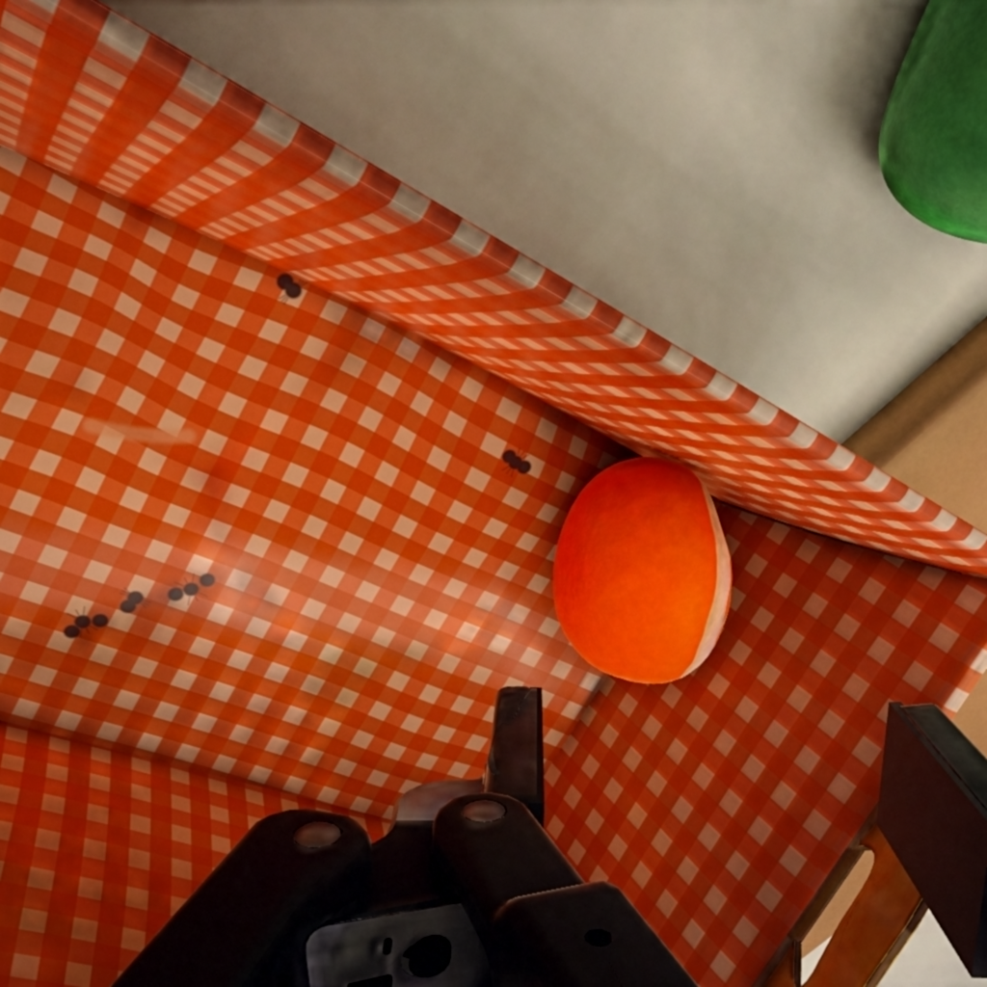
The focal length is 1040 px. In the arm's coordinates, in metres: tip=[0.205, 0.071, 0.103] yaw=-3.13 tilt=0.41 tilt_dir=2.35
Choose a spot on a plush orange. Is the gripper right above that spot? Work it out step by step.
Plush orange: pixel (660, 562)
Going straight down, the gripper lands at: (514, 432)
Error right in the picture ≈ 0.021 m
Error up in the picture ≈ -0.012 m
Picture right, in the arm's axes = (cos(yaw), sin(yaw)) = (cos(-3.13), sin(-3.13)) = (-1.000, -0.012)
Picture up, in the arm's axes = (-sin(yaw), cos(yaw)) = (0.012, -1.000)
Move = error right · picture right + error up · picture up = 0.021 · (-1.000, -0.012) + (-0.012) · (0.012, -1.000) = (-0.021, 0.012) m
Target = tip + move = (0.205, 0.071) + (-0.021, 0.012) = (0.184, 0.083) m
Length of the move = √((-0.021)² + 0.012²) = 0.024 m
Lined up (within 0.02 m)? 0.024 ≥ 0.02, so no
